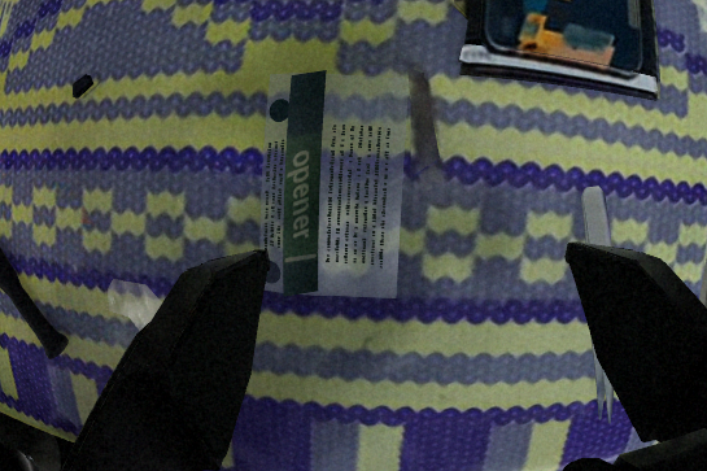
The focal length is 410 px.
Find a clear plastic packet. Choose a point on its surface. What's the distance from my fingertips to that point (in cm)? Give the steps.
Where the fingertips would meet: at (421, 255), depth ≈ 10.3 cm
Clear plastic packet: at (336, 144), depth ≈ 15.1 cm
Forward = object depth - fingertip depth = 15.1 - 10.3 = 4.8 cm
Right of the fingertips ≈ -3.1 cm
Down from the fingertips ≈ -3.7 cm
Straight-line distance = √(forward² + right² + down²) = √(4.8² + (-3.1)² + (-3.7)²) = 6.8 cm
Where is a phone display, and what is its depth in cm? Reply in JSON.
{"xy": [645, 86], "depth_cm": 15.1}
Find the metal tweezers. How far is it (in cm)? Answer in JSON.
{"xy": [599, 217], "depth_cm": 15.9}
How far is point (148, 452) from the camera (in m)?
0.046
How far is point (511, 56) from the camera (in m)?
0.146
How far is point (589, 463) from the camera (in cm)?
2.3
